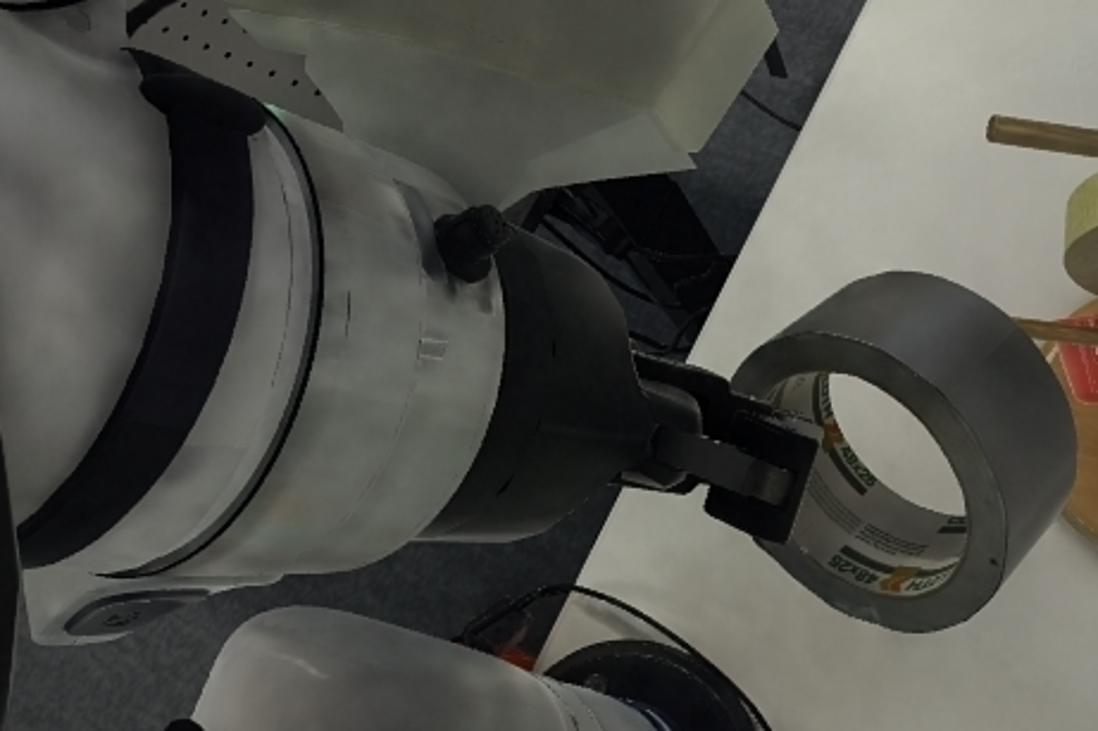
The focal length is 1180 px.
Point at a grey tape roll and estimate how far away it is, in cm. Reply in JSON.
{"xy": [963, 351], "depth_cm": 33.8}
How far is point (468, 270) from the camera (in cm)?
21.8
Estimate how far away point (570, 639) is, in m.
0.68
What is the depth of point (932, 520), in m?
0.40
